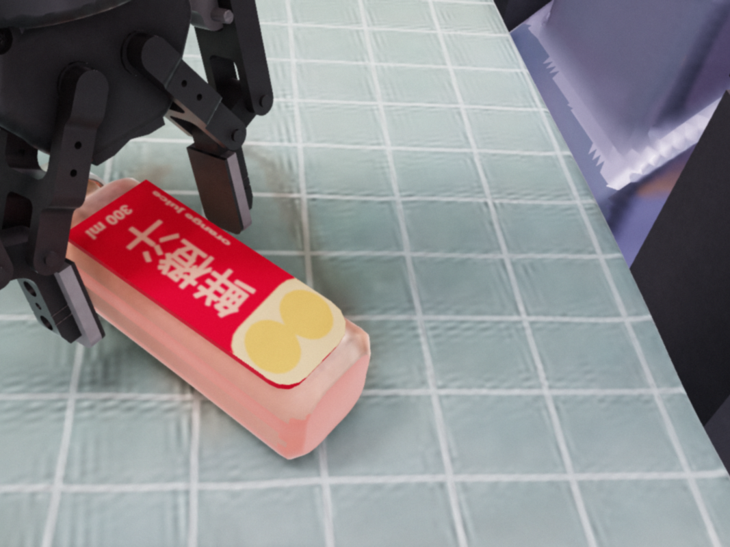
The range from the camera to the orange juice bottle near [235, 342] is 28.0 cm.
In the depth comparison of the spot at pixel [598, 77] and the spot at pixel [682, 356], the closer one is the spot at pixel [682, 356].
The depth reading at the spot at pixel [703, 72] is 64.6 cm.
